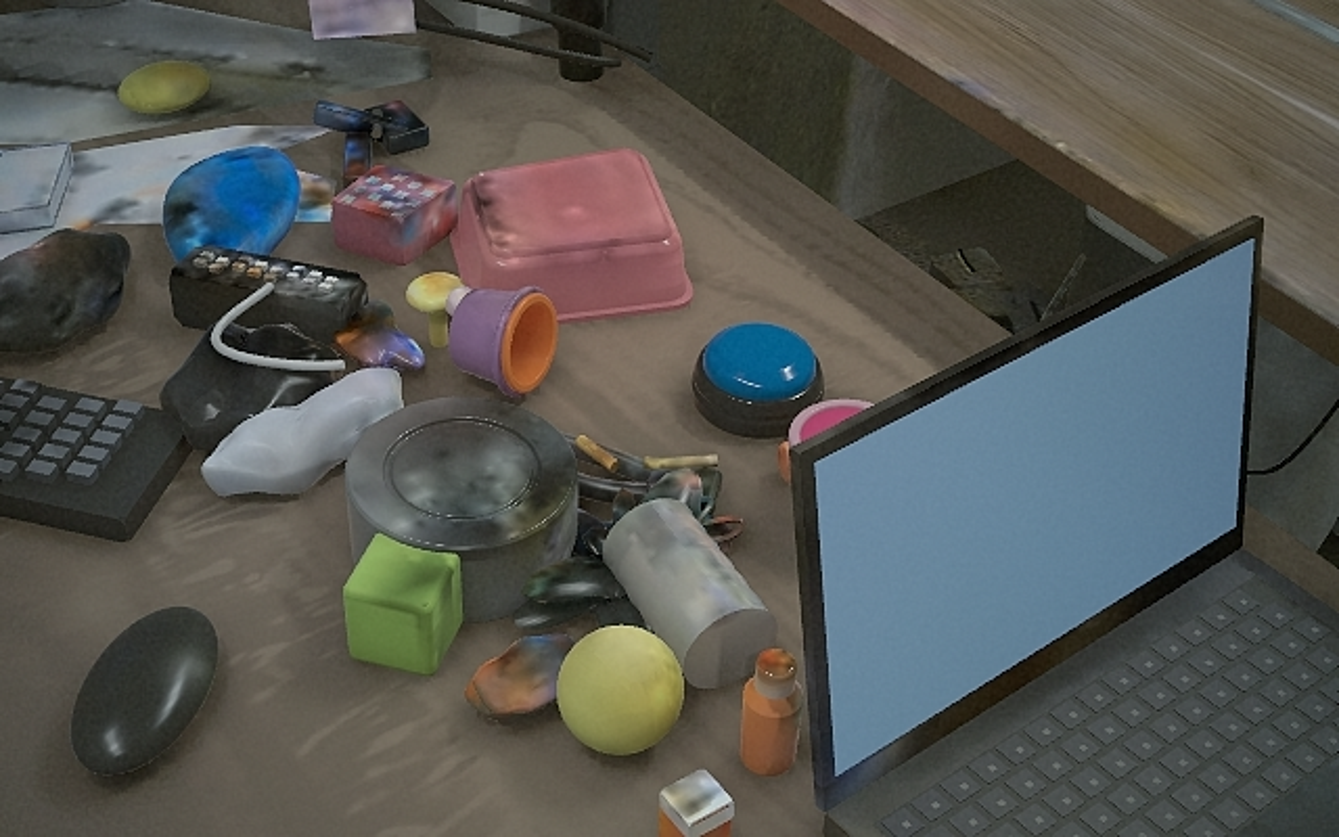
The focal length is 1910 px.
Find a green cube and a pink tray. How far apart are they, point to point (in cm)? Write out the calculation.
Green cube: at (409, 586), depth ≈ 100.4 cm
Pink tray: at (572, 252), depth ≈ 125.9 cm
Gap in the image plane ≈ 21.1 cm
Depth gap = 125.9 - 100.4 = 25.5 cm
Total distance = √(gap in the image plane² + depth gap²) = √(21.1² + 25.5²) = 33.1 cm
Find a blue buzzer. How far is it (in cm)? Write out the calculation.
Pixel: (766, 379)
Opposite edges: (690, 380), (823, 380)
Span in pixels = 823 - 690 = 133 px
Real span ≈ 8.4 cm
Depth = focal length × real span / span in pixels = 1910 × 8.4 / 133 = 120.6 cm
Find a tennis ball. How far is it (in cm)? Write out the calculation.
Pixel: (611, 708)
Opposite edges: (575, 735), (666, 644)
Span in pixels = √((666 - 575)² + (735 - 644)²) = 129 px
Real span ≈ 6.5 cm
Depth = focal length × real span / span in pixels = 1910 × 6.5 / 129 = 96.2 cm
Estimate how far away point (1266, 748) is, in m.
0.98
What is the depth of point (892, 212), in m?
2.73
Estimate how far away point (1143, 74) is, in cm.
127.6
